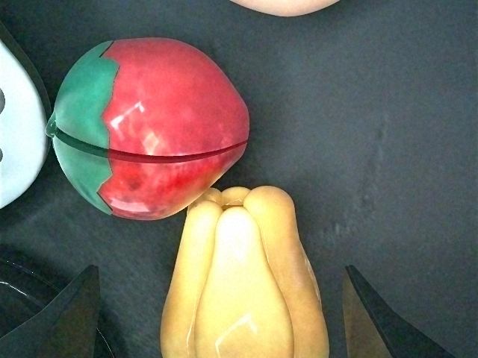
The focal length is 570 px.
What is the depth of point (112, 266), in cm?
19.5
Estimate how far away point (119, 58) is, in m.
0.135
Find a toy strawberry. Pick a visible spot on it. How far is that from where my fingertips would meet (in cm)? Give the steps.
Where the fingertips would meet: pixel (221, 283), depth ≈ 16.8 cm
Toy strawberry: pixel (133, 103), depth ≈ 12.9 cm
Forward = object depth − fingertip depth = 12.9 − 16.8 = -3.9 cm
Right of the fingertips ≈ -1.9 cm
Down from the fingertips ≈ -4.8 cm
Distance = √(forward² + right² + down²) = √((-3.9)² + (-1.9)² + (-4.8)²) = 6.5 cm
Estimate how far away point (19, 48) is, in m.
0.148
